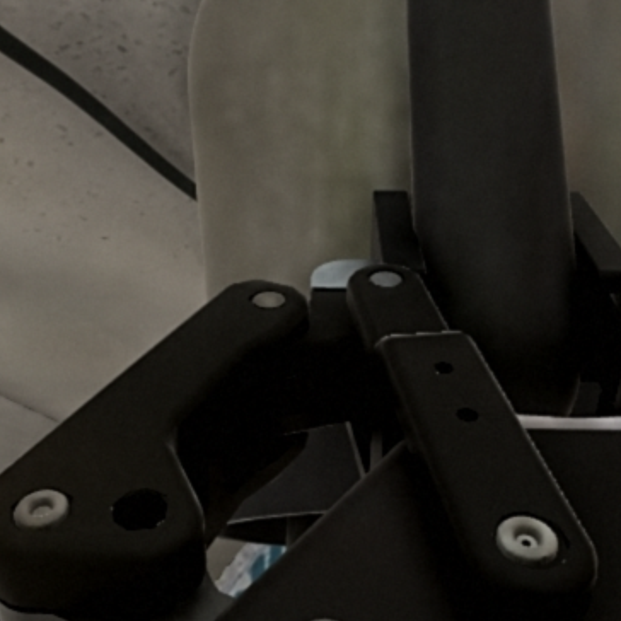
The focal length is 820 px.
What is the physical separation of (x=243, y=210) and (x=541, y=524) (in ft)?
0.49

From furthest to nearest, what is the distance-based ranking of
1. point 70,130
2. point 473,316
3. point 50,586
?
1. point 70,130
2. point 473,316
3. point 50,586

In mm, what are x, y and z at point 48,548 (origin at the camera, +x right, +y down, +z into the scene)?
(-25, 23, 78)

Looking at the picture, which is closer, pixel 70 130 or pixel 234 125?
pixel 234 125

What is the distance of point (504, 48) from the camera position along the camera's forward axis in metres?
0.14

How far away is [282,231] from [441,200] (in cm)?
6.6

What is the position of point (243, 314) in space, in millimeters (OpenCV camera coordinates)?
(-10, 1, 115)

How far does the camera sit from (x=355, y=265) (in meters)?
0.14

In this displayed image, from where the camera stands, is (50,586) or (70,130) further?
(70,130)

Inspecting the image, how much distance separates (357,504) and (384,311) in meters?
0.04

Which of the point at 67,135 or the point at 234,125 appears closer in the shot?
the point at 234,125

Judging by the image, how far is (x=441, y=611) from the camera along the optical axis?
74mm

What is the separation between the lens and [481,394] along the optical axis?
0.299 ft

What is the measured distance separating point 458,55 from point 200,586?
103 millimetres

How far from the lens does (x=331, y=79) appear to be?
0.652 ft

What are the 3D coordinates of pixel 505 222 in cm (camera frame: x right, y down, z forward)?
(3.3, -1.5, 13.7)

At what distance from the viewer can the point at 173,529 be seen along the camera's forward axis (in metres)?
0.08

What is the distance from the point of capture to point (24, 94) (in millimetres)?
328

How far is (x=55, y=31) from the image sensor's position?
298 mm

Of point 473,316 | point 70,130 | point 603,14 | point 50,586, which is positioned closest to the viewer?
point 50,586

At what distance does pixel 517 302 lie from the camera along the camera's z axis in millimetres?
133
